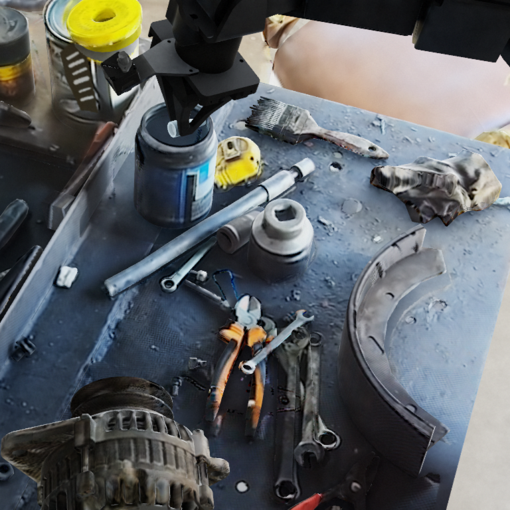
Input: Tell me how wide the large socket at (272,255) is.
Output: About 0.2 ft
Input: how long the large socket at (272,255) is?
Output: About 0.3 ft
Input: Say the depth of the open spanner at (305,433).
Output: About 3.8 ft
